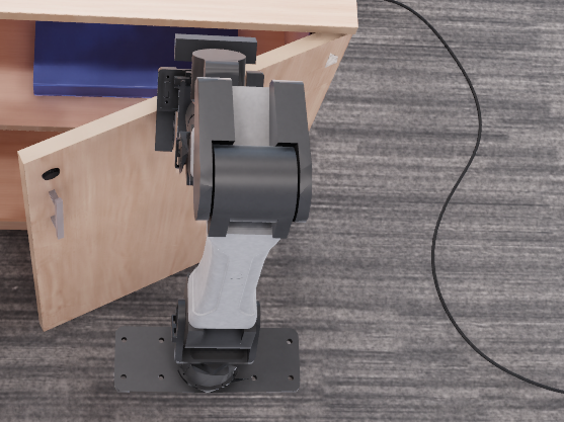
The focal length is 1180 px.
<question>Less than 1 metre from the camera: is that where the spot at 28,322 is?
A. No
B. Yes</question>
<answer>A.</answer>
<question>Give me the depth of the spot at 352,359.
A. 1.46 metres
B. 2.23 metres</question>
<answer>B.</answer>
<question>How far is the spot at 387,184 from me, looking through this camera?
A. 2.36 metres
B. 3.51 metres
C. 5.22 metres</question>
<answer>A.</answer>
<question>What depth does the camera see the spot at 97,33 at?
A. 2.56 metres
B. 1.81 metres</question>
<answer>B.</answer>
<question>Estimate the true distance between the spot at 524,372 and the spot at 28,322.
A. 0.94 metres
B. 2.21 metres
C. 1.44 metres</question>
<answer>A.</answer>
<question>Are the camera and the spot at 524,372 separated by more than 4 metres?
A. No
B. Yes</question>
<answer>A.</answer>
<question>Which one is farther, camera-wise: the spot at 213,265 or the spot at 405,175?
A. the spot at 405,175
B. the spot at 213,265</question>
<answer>A.</answer>
